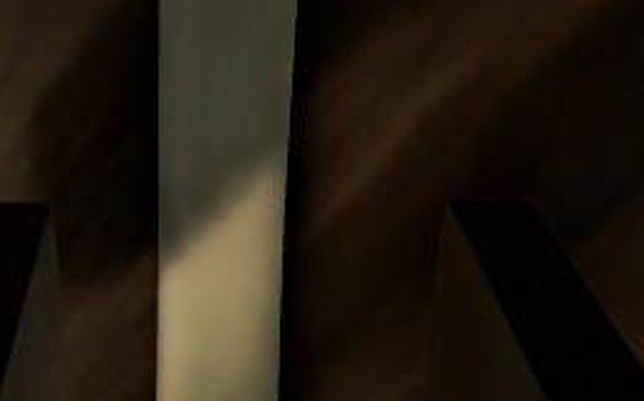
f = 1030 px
how far away is pixel (211, 100) from pixel (253, 352)
Give it in inches. -> 1.0 inches
What's the depth of pixel (132, 226) in this frame in inches? -> 3.9 inches
If I'm looking through this camera, how far away is pixel (350, 21) in inches? -> 3.5 inches
Estimate, in the real 3D scene, the distance from pixel (95, 110) to pixel (590, 216). Give it in inches. -> 1.9 inches
Depth of pixel (452, 80) from the viewer in inches? -> 3.7 inches
From this vantage point, how far off is pixel (95, 110) in inches? -> 3.6 inches
From the viewpoint of this shot, is pixel (211, 100) under 6.3 inches away? True or false? -> true
how far away is pixel (253, 352) from the camera in this shot
Give it in inches. -> 3.9 inches
